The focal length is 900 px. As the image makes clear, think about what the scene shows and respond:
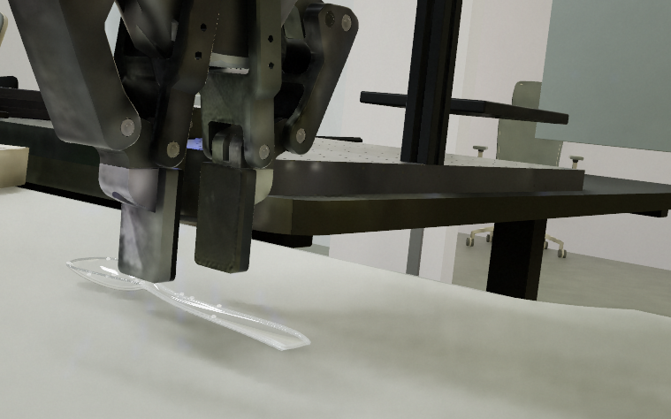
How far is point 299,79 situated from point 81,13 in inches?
4.07

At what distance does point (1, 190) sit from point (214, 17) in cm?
38.0

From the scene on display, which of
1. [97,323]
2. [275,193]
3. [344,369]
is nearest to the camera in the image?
[344,369]

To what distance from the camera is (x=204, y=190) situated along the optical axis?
329 millimetres

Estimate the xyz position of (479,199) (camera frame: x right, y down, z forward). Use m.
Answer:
(0.133, -0.009, 0.829)

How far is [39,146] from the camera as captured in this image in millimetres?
790

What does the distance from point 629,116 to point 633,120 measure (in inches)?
0.49

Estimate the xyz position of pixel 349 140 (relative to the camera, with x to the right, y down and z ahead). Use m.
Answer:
(0.022, -0.109, 1.421)

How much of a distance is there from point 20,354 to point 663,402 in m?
0.181

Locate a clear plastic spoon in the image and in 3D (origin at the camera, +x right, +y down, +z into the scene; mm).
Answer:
(120,281), at (-77, 26, 322)

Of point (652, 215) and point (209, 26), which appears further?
point (652, 215)

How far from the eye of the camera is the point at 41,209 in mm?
539

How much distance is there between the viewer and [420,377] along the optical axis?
0.848 feet

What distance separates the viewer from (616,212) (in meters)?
1.130

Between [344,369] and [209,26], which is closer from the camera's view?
[344,369]

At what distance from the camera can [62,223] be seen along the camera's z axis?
490 millimetres

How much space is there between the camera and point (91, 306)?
1.003 ft

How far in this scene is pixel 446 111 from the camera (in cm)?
81.8
